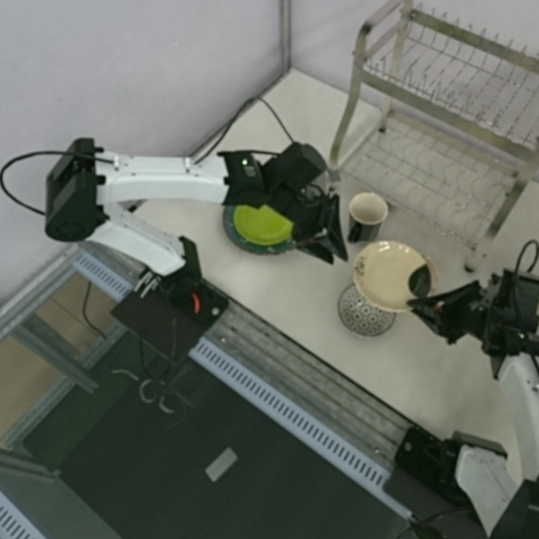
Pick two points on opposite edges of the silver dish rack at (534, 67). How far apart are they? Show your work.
Real span: about 38.5 cm
Edge pixels: (351, 76), (535, 172)
Apparent span = sqrt((535 - 351)^2 + (172 - 76)^2) = 208 px
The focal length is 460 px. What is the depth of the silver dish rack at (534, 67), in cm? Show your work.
Depth = focal length * real span / apparent span = 460 * 38.5 / 208 = 85.1 cm
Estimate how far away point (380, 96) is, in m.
1.369
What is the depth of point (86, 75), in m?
0.880
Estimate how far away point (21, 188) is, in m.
0.880
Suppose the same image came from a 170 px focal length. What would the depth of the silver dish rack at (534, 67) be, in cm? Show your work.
Depth = focal length * real span / apparent span = 170 * 38.5 / 208 = 31.5 cm
